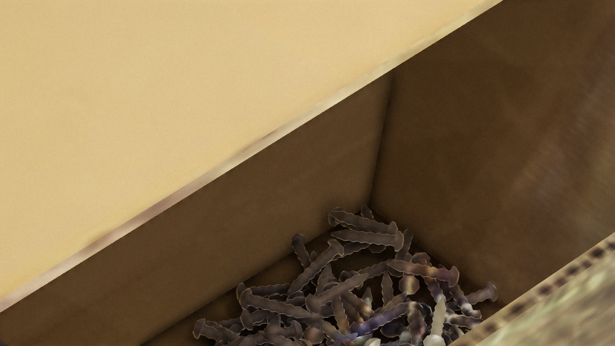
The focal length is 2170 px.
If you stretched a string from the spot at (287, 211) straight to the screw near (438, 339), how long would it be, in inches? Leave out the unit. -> 2.1
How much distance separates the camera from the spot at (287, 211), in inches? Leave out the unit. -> 20.3
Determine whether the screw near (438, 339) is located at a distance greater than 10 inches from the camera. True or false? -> True
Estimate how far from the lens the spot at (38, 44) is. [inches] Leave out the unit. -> 15.4
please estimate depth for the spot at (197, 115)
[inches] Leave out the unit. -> 14.8
